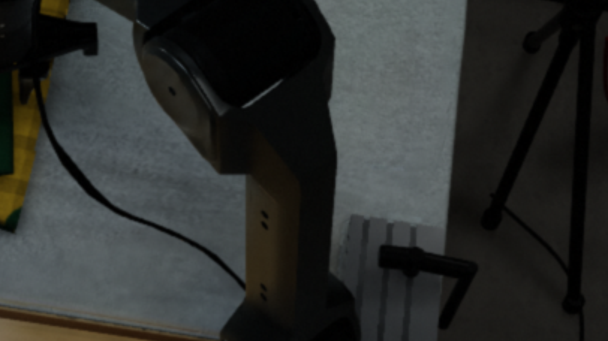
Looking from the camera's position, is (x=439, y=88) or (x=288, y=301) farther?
(x=439, y=88)

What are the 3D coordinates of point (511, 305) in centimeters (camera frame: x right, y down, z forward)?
(28.3, 18.5, 216.0)

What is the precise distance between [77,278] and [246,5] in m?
0.438

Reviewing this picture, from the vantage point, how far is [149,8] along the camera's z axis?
90.2 cm

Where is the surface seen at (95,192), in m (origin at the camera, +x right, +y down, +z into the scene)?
(-0.146, 0.015, 1.097)

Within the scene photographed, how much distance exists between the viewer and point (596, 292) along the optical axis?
2.186m

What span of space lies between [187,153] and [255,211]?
36.8 cm

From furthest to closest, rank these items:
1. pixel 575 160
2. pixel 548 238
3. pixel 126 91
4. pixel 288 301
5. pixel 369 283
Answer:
1. pixel 548 238
2. pixel 575 160
3. pixel 126 91
4. pixel 369 283
5. pixel 288 301

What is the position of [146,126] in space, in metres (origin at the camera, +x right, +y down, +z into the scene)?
(-0.135, -0.038, 1.339)

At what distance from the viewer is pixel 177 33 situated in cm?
88.4

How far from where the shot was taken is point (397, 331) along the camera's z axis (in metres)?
1.253

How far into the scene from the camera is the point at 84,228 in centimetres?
128.6

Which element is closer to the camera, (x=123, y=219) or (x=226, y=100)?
(x=226, y=100)

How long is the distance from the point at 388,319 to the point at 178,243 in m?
0.183

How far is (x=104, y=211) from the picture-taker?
129.5 centimetres

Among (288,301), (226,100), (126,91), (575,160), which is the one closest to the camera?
(226,100)

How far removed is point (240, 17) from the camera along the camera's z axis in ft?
2.914

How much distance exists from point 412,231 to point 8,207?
1.090 feet

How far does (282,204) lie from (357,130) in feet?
1.424

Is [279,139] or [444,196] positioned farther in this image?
[444,196]

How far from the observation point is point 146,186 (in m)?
1.311

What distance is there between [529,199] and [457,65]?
867 mm

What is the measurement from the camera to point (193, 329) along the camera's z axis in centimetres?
125.4
